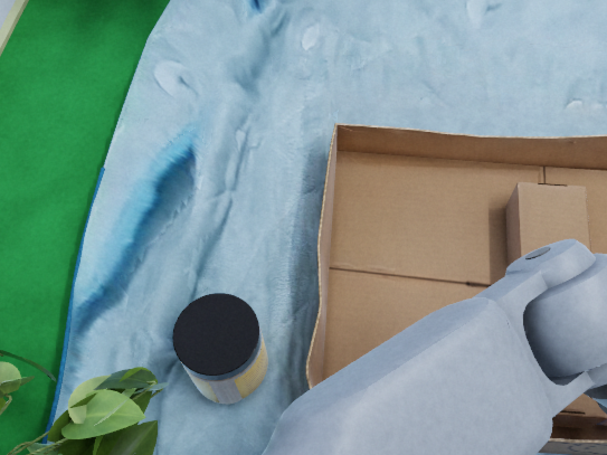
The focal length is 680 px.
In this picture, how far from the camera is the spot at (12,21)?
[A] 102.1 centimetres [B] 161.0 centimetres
[A]
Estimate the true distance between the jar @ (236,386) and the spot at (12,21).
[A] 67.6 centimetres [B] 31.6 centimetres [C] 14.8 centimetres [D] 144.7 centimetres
[A]
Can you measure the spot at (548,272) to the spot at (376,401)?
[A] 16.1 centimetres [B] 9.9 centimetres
[A]
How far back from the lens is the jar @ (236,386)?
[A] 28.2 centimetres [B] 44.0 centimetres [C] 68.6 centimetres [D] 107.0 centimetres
[C]
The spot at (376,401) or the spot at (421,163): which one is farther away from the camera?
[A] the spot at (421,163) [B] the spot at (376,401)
[A]
